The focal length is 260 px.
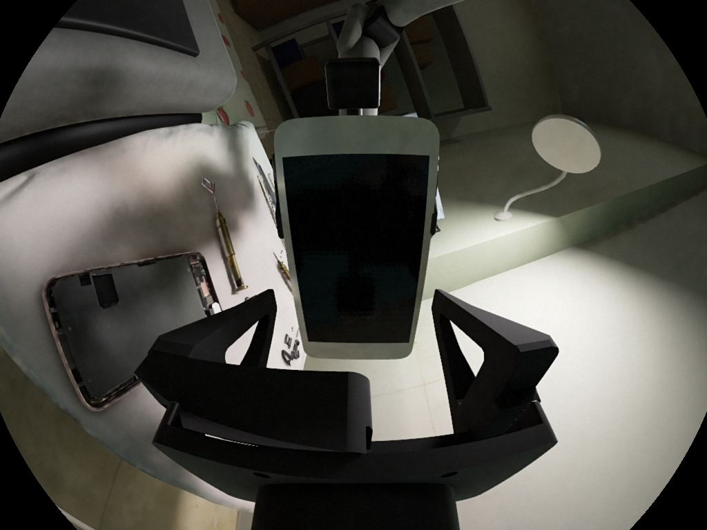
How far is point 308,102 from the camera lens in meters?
1.491

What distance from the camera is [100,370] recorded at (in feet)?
0.302

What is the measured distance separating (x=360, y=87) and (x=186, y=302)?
220 mm

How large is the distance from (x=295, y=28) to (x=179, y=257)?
1795 mm

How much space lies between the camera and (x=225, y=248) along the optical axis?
0.263m

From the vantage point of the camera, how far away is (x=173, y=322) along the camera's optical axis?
0.165 metres

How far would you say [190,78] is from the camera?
0.614ft

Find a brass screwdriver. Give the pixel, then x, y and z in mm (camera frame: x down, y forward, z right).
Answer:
(229, 251), at (-15, 264, -134)

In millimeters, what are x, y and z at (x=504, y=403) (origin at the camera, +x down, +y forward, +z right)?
(47, 71, 51)

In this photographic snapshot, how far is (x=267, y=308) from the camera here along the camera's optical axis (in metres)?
0.129

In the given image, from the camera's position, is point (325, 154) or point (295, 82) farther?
point (295, 82)

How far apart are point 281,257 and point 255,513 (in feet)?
1.280

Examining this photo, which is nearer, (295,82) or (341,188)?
(341,188)

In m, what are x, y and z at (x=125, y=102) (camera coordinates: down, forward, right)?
(-0.136, 0.131, -0.191)

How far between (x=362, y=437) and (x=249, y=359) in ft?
0.289

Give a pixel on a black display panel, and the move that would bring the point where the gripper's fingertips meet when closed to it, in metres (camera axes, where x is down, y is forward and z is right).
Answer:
(329, 225), offset (-0.039, -0.012, -0.013)

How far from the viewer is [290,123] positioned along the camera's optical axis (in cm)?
10.6

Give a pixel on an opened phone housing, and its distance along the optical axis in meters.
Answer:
[192, 258], 0.214 meters

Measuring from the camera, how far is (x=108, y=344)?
0.104 meters

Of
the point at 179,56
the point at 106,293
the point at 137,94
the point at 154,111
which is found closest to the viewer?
the point at 106,293
